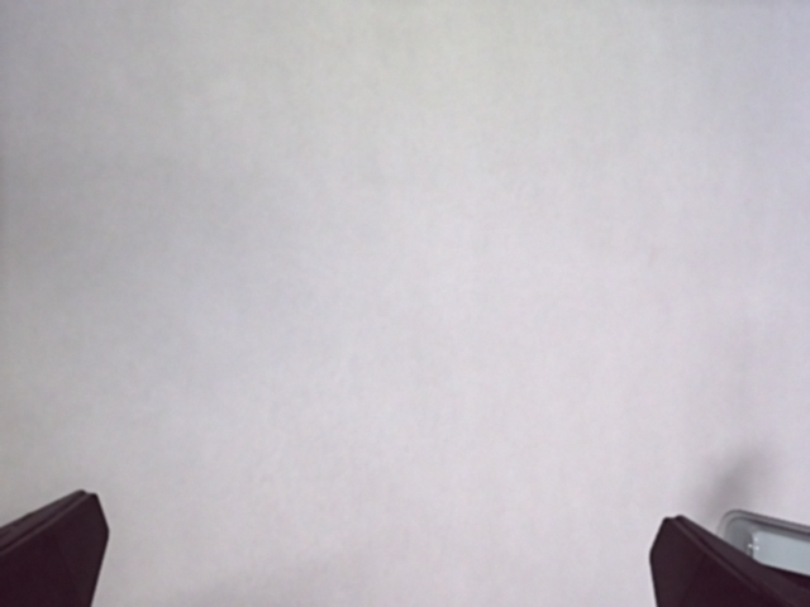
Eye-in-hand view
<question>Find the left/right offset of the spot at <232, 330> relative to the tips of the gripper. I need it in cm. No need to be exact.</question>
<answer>left by 4 centimetres</answer>
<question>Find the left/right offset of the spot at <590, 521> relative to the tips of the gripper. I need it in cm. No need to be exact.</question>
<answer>right by 7 centimetres</answer>
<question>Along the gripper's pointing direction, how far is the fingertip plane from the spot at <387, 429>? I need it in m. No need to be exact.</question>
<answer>0.08 metres</answer>
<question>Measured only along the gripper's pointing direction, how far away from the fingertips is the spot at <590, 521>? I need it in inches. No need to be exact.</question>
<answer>5 inches</answer>
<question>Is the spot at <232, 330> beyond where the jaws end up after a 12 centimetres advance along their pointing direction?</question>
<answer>no</answer>
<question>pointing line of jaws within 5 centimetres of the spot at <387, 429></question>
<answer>no</answer>
